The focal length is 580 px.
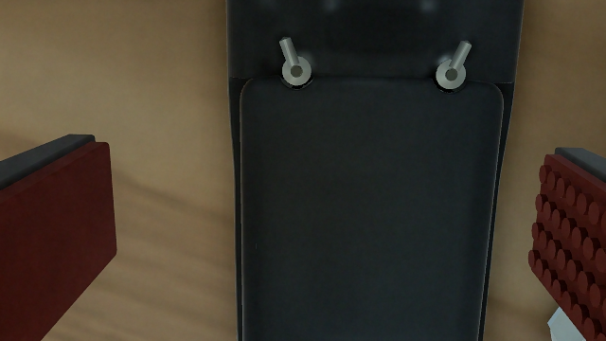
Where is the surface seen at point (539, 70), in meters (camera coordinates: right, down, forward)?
(0.065, -0.027, 0.159)

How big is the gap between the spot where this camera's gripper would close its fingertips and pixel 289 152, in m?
0.035

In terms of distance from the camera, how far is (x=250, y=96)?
142 millimetres

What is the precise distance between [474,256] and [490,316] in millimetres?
40

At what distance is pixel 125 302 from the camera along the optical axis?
184 mm

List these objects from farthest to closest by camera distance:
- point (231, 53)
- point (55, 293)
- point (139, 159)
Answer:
point (139, 159) > point (231, 53) > point (55, 293)

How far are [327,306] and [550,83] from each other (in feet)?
0.284

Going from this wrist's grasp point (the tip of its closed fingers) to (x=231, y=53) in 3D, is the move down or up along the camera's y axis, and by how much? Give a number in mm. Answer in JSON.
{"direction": "up", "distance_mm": 33}

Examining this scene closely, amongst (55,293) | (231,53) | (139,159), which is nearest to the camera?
(55,293)

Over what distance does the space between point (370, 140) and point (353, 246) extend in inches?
1.11

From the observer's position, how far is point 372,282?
0.497ft

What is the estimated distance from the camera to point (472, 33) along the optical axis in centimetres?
13.7

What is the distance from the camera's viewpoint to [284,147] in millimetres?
143

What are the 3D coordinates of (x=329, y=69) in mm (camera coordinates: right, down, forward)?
(6, -24, 138)

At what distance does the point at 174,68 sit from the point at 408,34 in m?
0.068

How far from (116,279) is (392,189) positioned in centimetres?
9.4

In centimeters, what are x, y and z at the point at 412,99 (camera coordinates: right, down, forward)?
(2.6, -1.7, 13.8)

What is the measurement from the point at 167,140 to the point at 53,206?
90 mm

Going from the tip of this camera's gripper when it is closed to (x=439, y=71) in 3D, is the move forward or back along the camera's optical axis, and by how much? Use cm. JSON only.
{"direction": "forward", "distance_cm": 2.6}

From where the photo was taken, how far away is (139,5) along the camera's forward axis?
0.159 m

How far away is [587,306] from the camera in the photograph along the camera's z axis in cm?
8.1

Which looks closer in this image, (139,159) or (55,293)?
(55,293)

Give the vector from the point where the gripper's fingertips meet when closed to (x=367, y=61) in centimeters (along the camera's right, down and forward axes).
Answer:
(1.2, -3.0, 2.6)

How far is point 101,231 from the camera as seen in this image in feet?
0.324

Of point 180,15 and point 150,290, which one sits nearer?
point 180,15

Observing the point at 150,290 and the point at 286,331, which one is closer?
the point at 286,331

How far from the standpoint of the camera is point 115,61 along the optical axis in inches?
6.45
